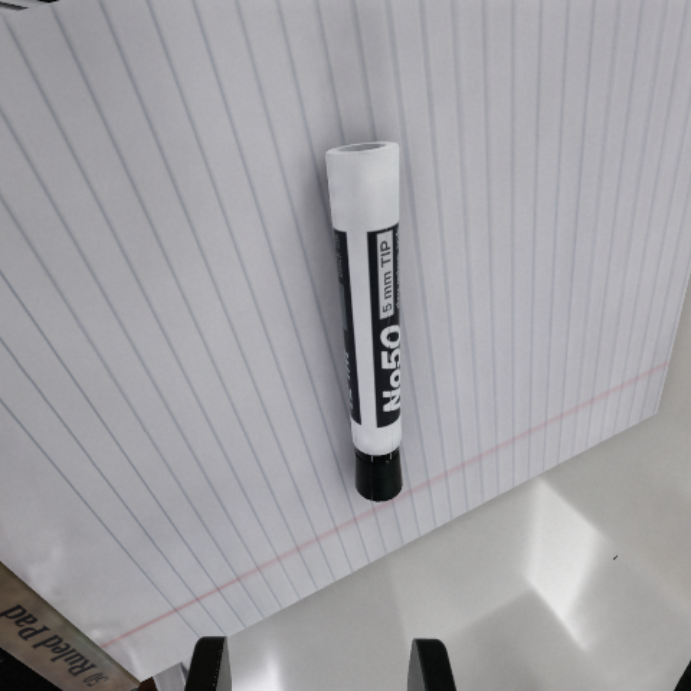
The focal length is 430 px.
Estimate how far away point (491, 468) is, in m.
0.199
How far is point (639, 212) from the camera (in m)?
0.157
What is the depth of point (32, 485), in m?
0.125
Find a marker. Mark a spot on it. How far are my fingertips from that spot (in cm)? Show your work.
Where the fingertips would meet: at (318, 655), depth ~ 10.5 cm
Marker: at (360, 258), depth ~ 11.0 cm
Forward = object depth - fingertip depth = 11.0 - 10.5 = 0.5 cm
Right of the fingertips ~ 1.1 cm
Down from the fingertips ~ -9.7 cm
Total distance = sqrt(forward**2 + right**2 + down**2) = sqrt(0.5**2 + 1.1**2 + (-9.7)**2) = 9.8 cm
